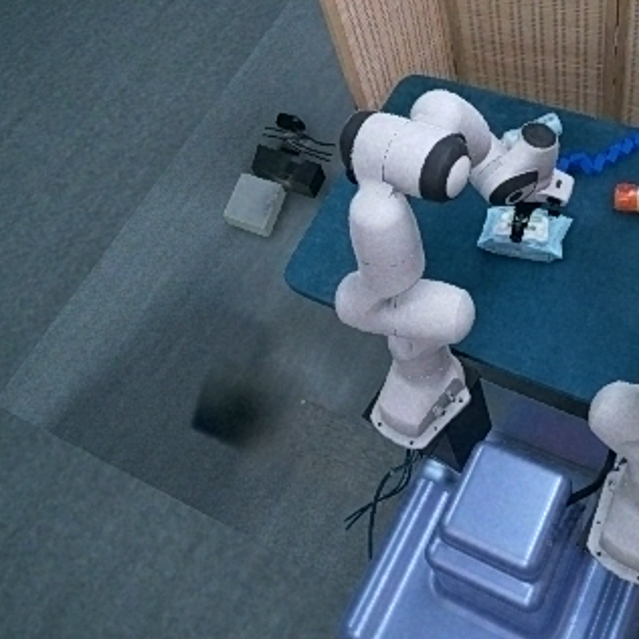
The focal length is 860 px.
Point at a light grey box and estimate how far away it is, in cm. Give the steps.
Location: (255, 197)
Edges: (245, 230), (263, 180)
Apparent span = sqrt((263 - 245)^2 + (230 - 180)^2) = 53 px
Real span ≈ 19.4 cm
Distance from the camera = focal length * real span / apparent span = 860 * 19.4 / 53 = 314.8 cm
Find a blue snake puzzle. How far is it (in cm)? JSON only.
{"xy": [601, 162], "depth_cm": 202.7}
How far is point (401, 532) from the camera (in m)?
2.010
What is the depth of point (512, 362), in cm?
182.6
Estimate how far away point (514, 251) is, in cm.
194.8
